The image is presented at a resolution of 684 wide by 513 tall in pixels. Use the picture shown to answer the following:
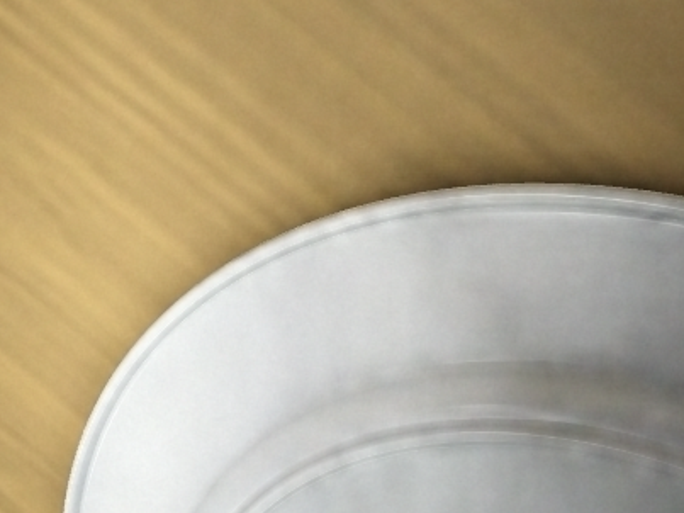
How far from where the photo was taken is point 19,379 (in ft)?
0.653

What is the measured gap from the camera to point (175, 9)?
16.0cm

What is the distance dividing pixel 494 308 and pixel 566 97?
0.029m

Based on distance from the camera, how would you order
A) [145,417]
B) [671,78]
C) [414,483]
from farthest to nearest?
[145,417], [414,483], [671,78]

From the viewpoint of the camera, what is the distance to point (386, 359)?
0.529ft

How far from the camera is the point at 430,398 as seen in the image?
0.157 meters

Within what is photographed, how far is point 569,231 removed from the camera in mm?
148

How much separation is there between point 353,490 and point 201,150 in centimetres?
5.5

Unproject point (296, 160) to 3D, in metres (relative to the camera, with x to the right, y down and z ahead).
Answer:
(-0.007, -0.014, 0.163)

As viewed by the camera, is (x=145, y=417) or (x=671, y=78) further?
(x=145, y=417)

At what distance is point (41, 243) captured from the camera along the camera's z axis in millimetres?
185

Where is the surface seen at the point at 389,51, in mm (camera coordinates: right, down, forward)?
(6, -27, 151)

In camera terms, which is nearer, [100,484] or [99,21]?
[99,21]

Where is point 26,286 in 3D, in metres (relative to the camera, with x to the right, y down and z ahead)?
(-0.053, 0.005, 0.190)

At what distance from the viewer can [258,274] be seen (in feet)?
0.553

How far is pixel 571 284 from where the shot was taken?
14.9cm

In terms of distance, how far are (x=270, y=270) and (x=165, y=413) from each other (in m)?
0.034

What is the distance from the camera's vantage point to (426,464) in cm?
15.9

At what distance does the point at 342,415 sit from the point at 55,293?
0.185 ft

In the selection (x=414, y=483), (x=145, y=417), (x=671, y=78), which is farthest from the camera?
(x=145, y=417)

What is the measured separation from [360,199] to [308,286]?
0.015 meters

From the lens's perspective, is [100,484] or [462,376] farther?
[100,484]

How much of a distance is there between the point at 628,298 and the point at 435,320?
0.026 meters
